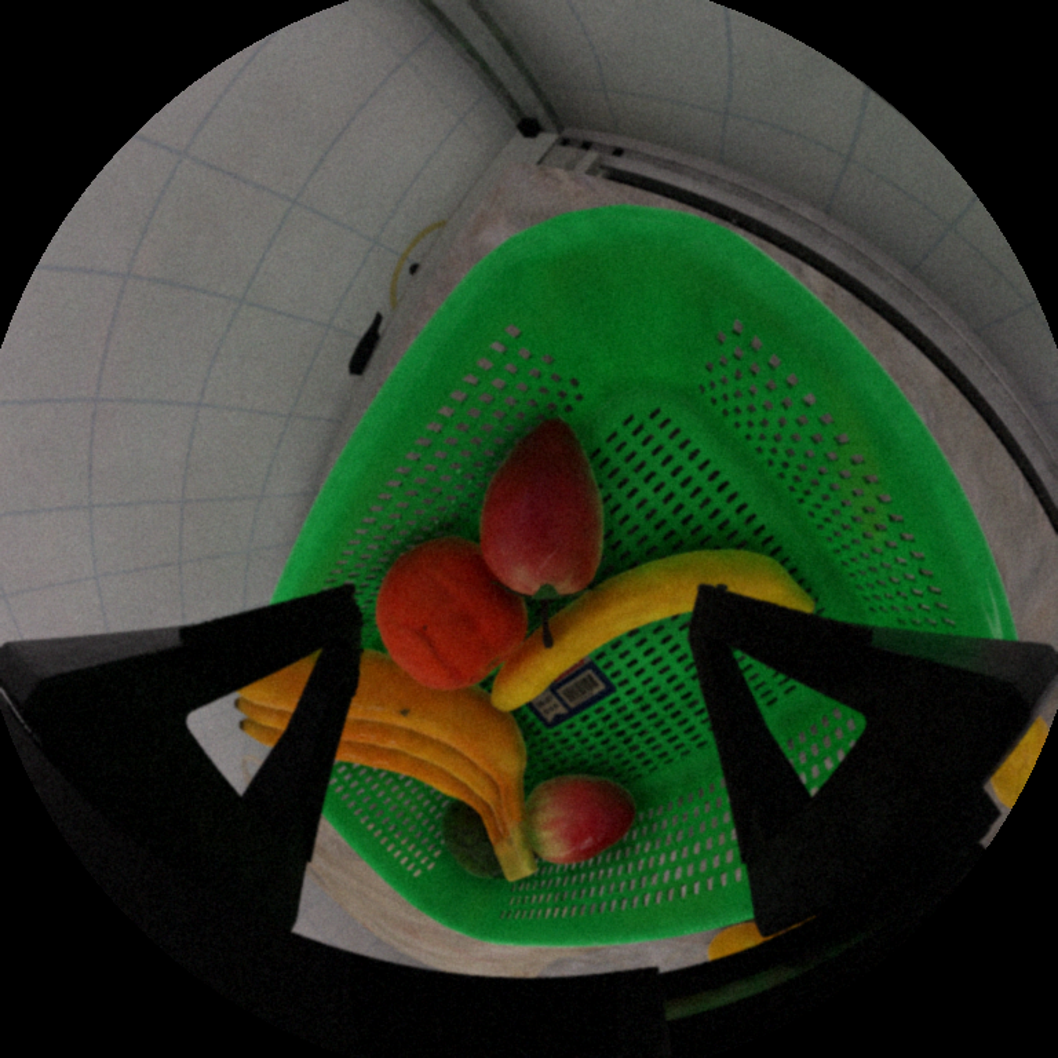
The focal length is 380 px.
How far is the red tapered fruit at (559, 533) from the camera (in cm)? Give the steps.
True span ≈ 5.1 cm
Edges: (479, 533), (603, 533)
Span in pixels = 603 − 479 = 124 px
Distance = focal length × true span / span in pixels = 380 × 5.1 / 124 = 15.6 cm
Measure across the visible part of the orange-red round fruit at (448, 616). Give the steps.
True span ≈ 7.2 cm
Edges: (399, 557), (493, 670)
Span in pixels = √((493 − 399)² + (670 − 557)²) = 147 px
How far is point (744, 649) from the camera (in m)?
0.063
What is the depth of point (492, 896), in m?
0.190
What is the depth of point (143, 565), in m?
0.186
